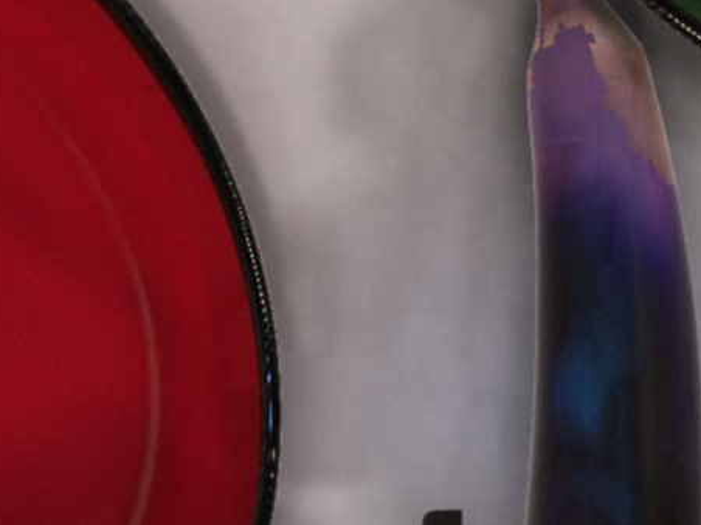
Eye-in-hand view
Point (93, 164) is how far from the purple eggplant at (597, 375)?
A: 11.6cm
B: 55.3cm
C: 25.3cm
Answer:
A
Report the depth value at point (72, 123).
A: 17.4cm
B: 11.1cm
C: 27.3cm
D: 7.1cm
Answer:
C
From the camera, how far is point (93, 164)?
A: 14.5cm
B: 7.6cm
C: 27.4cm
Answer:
C
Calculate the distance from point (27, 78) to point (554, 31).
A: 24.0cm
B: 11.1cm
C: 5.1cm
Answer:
B
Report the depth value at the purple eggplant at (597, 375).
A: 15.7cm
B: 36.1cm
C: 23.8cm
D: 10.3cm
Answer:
C
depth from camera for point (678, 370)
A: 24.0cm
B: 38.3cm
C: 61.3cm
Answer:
A
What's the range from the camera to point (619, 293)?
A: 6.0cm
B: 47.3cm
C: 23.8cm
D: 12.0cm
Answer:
C
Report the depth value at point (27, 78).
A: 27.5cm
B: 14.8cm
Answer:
A
